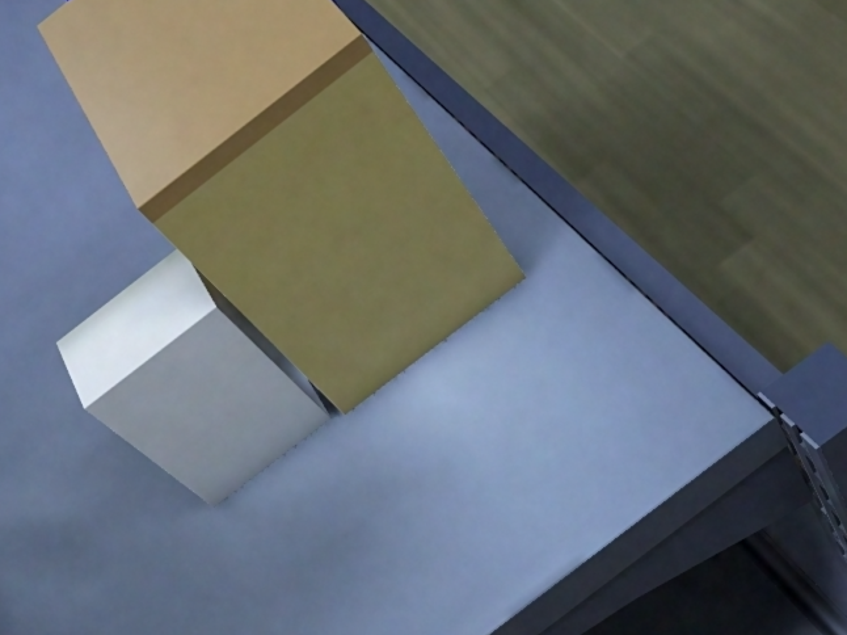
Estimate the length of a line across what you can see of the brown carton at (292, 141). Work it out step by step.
True size ≈ 9.0 cm
Edges: (169, 241), (385, 68)
Size in pixels = √((385 − 169)² + (241 − 68)²) = 277 px
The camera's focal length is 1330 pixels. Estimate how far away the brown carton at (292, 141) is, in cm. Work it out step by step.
Distance from the camera = focal length × true size / size in pixels = 1330 × 9.0 / 277 = 43.2 cm
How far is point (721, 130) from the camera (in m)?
2.02
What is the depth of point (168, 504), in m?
0.55
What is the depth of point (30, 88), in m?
0.76
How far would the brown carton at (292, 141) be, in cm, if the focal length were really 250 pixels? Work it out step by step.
Distance from the camera = focal length × true size / size in pixels = 250 × 9.0 / 277 = 8.1 cm
